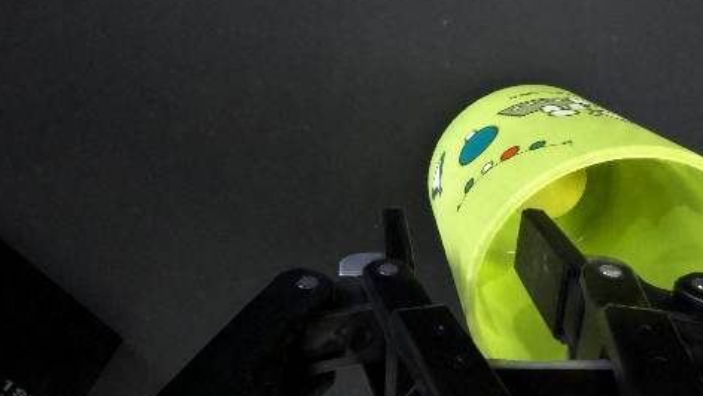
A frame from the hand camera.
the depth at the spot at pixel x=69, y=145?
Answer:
240 millimeters
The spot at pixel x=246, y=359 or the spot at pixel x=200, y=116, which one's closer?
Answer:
The spot at pixel x=246, y=359
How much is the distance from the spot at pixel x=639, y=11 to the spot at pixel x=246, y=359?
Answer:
207 millimeters
